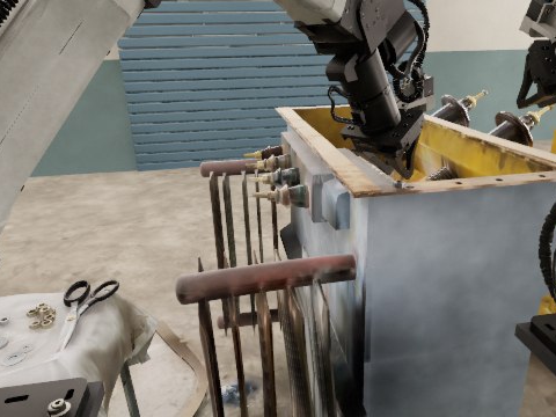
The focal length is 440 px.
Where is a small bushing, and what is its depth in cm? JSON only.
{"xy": [293, 199], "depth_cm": 91.5}
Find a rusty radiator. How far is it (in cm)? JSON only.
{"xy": [192, 284], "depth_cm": 72.5}
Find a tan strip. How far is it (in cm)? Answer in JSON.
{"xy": [194, 364], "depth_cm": 175.1}
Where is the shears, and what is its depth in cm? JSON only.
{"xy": [71, 323], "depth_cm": 77.2}
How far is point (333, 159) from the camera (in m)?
0.822
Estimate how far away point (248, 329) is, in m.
1.969
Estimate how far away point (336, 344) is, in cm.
98.2
